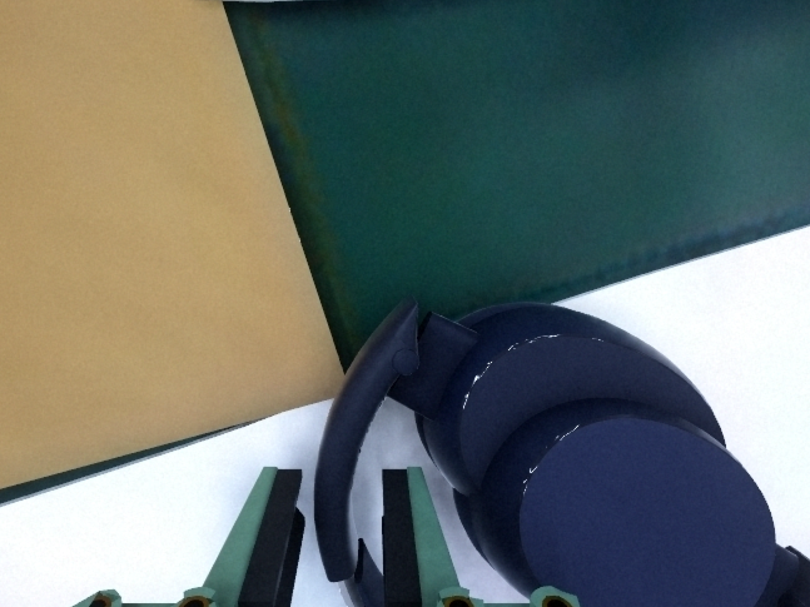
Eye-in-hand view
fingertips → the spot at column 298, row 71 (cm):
14.0
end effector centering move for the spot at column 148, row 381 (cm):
6.6 left and 3.0 up
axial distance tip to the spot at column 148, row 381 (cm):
2.4
